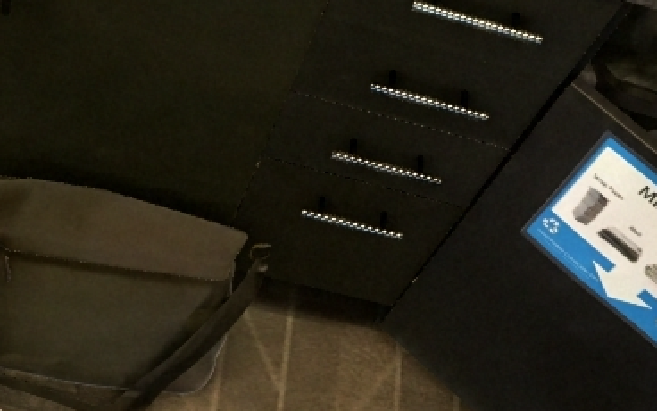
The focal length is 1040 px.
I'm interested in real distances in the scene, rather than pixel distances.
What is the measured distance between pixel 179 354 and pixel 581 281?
0.580m

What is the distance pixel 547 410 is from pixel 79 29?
91.7 cm

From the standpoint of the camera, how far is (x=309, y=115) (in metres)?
1.364

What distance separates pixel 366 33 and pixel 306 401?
2.296 ft

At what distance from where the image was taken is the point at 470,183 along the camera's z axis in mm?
1454

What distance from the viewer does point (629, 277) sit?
1380 mm

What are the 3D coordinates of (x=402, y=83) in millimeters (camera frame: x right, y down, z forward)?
(91, -151, 1304)

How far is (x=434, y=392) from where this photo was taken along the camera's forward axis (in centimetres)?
178.4

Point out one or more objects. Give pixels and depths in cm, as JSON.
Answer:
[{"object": "dark bag", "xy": [38, 265], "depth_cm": 148.2}, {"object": "drawer", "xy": [395, 92], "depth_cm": 126.6}, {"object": "mixed paper cabinet door", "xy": [575, 369], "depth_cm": 154.5}]

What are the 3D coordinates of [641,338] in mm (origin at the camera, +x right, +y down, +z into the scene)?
(424, 181, 1430)

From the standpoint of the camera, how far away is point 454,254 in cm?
157.3

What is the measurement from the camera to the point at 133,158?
4.796 feet

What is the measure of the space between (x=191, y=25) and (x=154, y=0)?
0.055 m

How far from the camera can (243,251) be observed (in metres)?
1.635

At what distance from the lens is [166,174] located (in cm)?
148.6
